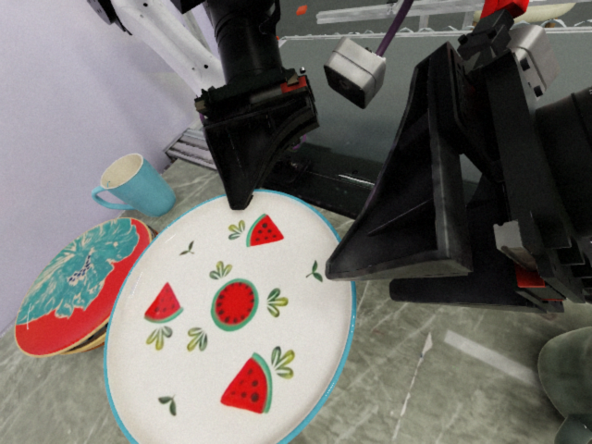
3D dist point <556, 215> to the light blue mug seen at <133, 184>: 496 millimetres
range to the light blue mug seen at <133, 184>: 416 millimetres
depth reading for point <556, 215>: 75 millimetres
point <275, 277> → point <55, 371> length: 423 millimetres
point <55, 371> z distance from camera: 371 millimetres
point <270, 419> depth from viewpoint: 154 millimetres
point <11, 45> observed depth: 386 millimetres
